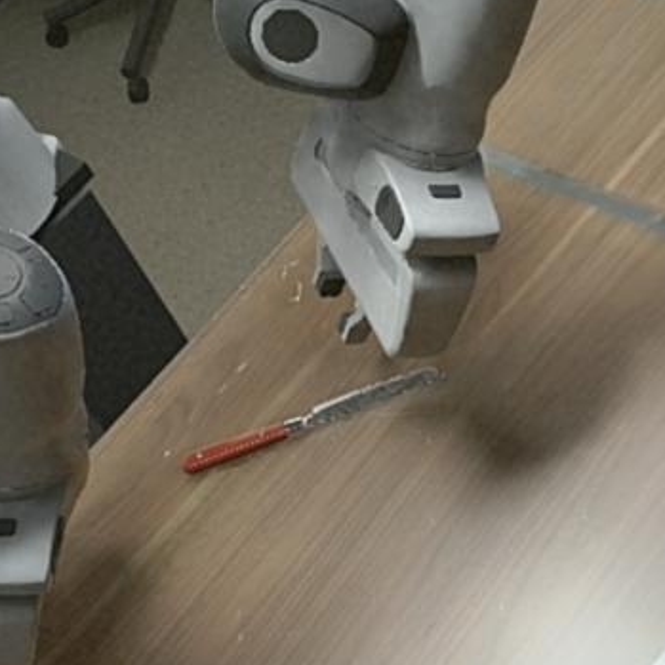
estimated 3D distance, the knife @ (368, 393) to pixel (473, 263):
0.21 m
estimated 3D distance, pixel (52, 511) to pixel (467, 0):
0.36 m
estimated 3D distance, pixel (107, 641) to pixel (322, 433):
0.22 m
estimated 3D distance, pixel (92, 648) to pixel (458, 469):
0.29 m
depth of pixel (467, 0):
0.69 m
